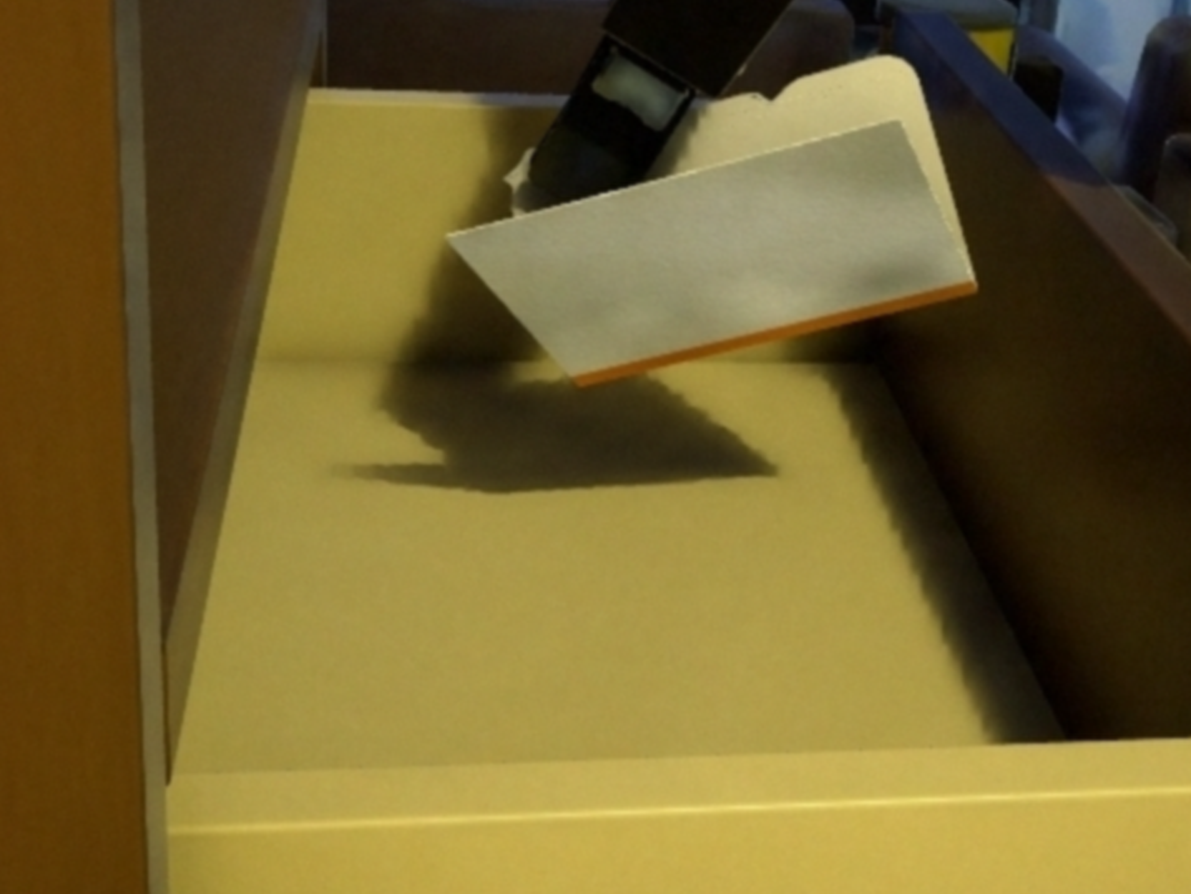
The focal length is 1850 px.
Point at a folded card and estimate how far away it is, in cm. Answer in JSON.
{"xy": [780, 244], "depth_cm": 37.1}
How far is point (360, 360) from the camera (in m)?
0.544
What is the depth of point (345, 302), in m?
0.537
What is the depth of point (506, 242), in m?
0.361
